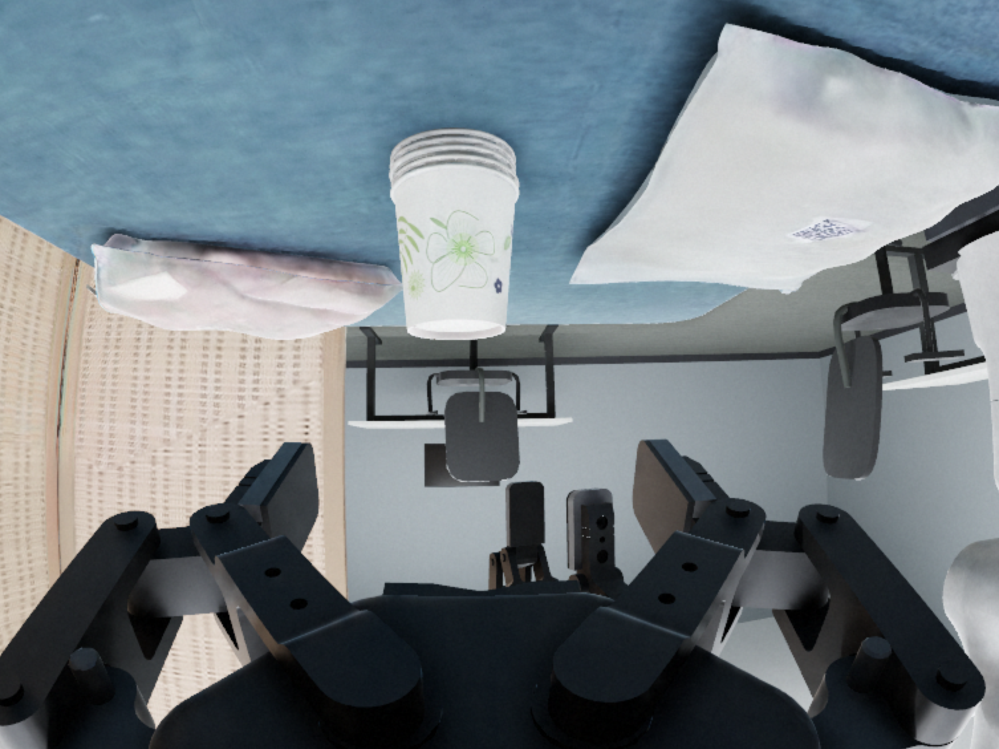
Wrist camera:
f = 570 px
<question>Is the frosted zip bag near column 165, row 299 to the gripper's left or to its right? Tell me briefly.</question>
<answer>Hmm, left.</answer>
<question>Along the approach direction, how far is the stacked white paper cups near column 475, row 245 past the fingertips? Tell me briefly.</question>
<answer>Estimated 14.6 cm.</answer>
<question>Compute the displacement from the fingertips to the surface at column 338, row 161 in the end-effector frame. Reply in plain English.</question>
<answer>7.8 cm left, 10.0 cm up and 19.4 cm forward, relative to the hand.</answer>
<question>Does the surface at column 248, row 7 appear on the left or right relative to the tool tip? Tell me briefly.</question>
<answer>Hmm, left.</answer>
<question>From the fingertips, how far forward (along the gripper axis) is the frosted zip bag near column 165, row 299? Answer in a sentence.</question>
<answer>That'd be 28.7 cm.</answer>
